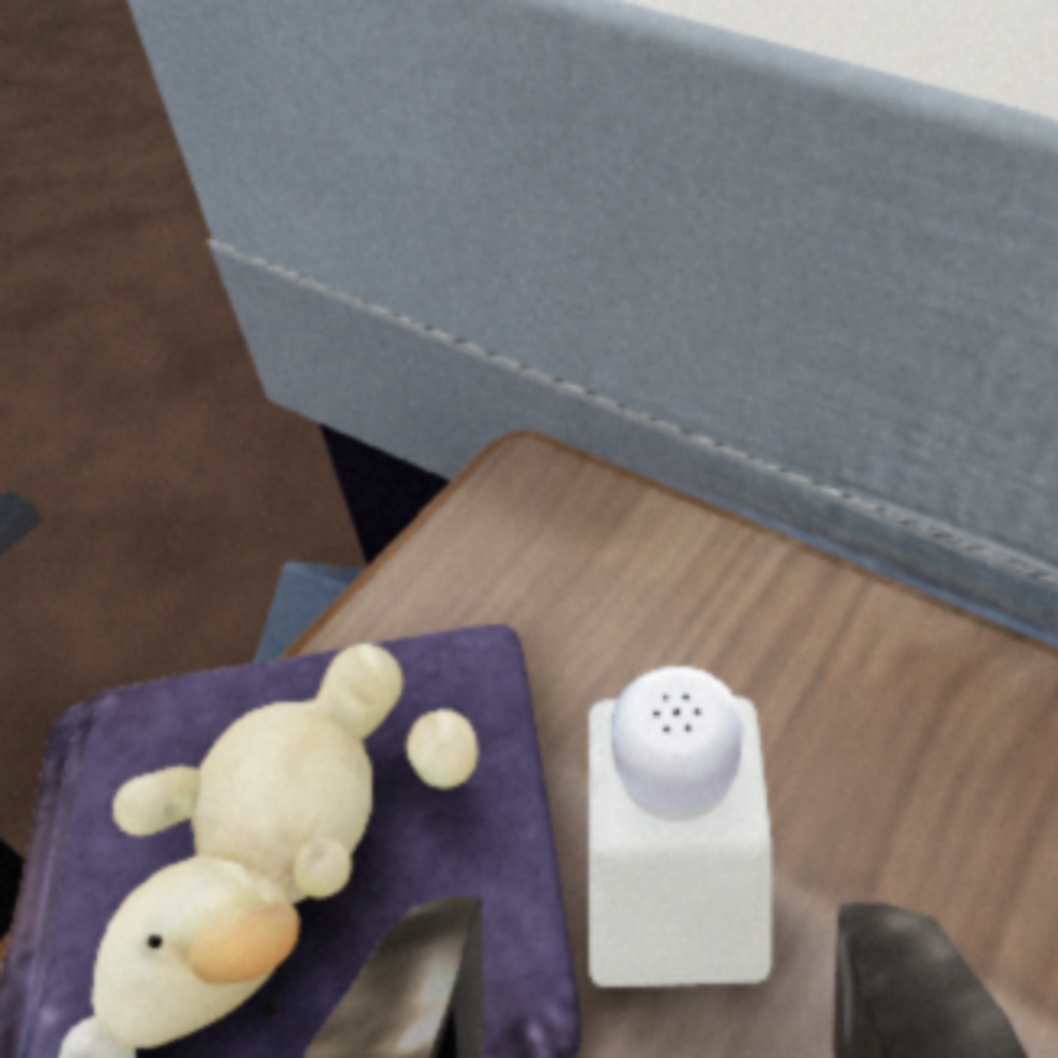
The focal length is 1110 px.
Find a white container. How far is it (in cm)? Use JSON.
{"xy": [642, 778], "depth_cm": 17.0}
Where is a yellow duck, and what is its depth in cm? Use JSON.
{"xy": [218, 926], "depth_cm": 18.7}
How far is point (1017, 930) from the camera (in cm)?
22.4
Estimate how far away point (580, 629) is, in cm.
27.5
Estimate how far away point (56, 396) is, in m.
1.342
